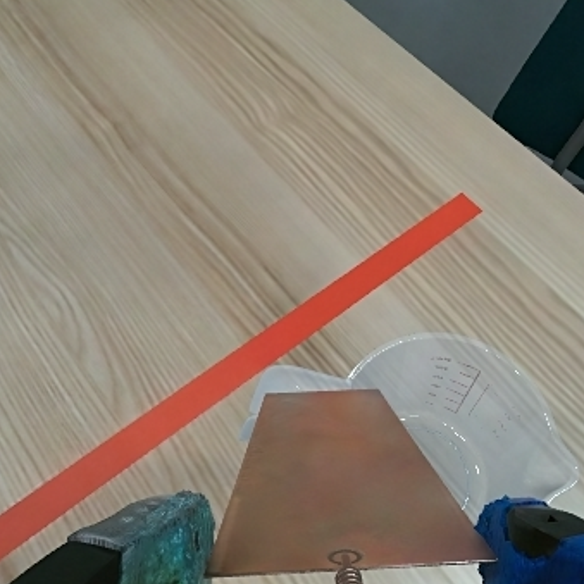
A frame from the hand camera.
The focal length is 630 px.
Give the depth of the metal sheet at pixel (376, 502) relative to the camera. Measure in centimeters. 12.2cm
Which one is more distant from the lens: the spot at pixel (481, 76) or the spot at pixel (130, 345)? the spot at pixel (481, 76)
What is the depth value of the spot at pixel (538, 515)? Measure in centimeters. 9.0cm
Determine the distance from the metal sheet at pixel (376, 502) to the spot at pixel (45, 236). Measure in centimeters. 35.5cm
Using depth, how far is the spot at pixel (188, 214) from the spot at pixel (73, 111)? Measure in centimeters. 13.2cm
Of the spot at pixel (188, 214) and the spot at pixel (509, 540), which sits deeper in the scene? the spot at pixel (188, 214)
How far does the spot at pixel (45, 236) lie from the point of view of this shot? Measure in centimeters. 42.1cm
